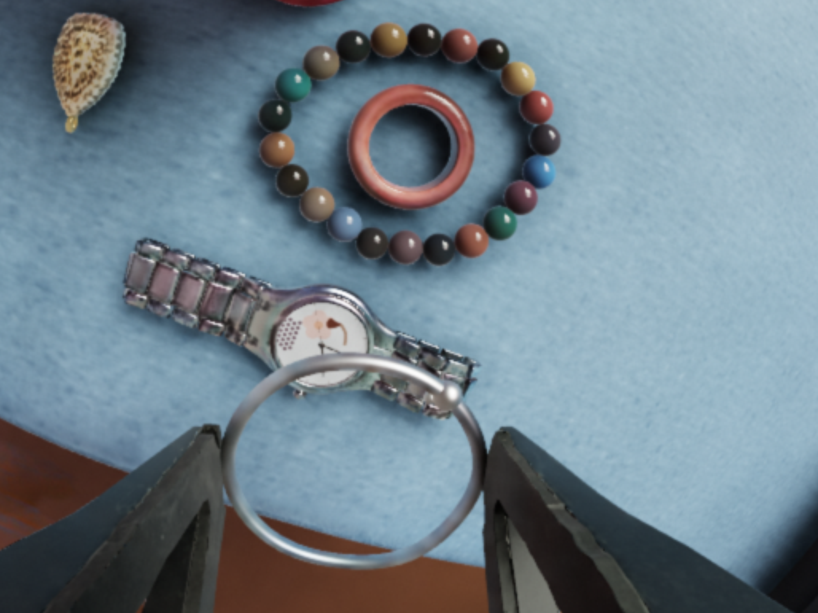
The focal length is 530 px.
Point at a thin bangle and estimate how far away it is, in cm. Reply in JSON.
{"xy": [451, 395], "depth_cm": 8.7}
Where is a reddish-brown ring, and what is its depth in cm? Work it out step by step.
Location: (440, 104)
Endpoints: (346, 147), (475, 147)
Size in the image = 475 − 346 = 129 px
Actual size ≈ 2.9 cm
Distance = focal length × actual size / size in the image = 530 × 2.9 / 129 = 11.9 cm
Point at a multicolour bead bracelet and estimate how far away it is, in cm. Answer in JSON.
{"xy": [441, 249], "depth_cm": 12.2}
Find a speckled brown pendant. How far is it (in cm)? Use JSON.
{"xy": [83, 69], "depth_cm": 10.4}
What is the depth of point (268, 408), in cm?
14.8
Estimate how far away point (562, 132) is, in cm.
11.9
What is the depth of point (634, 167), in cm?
12.2
